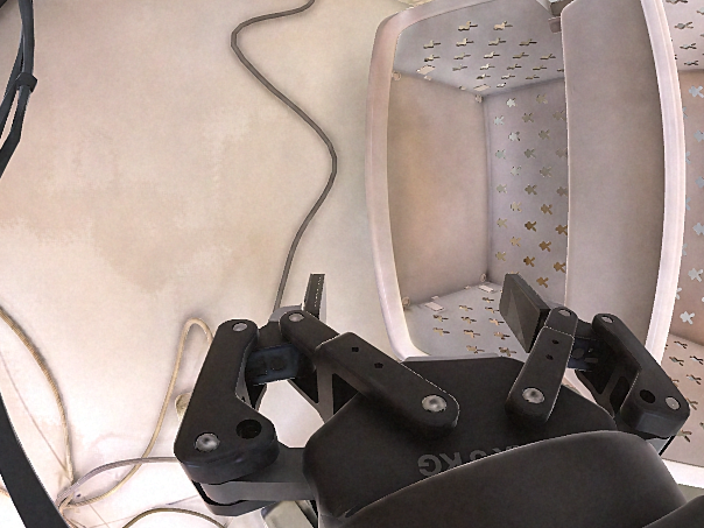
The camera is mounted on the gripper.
Should the jaws be shifted right to match up with the spot at pixel 701,169?
Yep
You're trying to reach the spot at pixel 185,350. Move left or right?
Left
In the wrist-mounted camera's picture, how far above or below the tool's aim does the spot at pixel 185,350 appear? A rough figure will do. Write numbers in words.
Down: twelve centimetres
Measured only along the gripper's pointing direction, how far away from the fingertips is the spot at pixel 185,350? A rough figure will do. Write numbers in words.
Nine centimetres
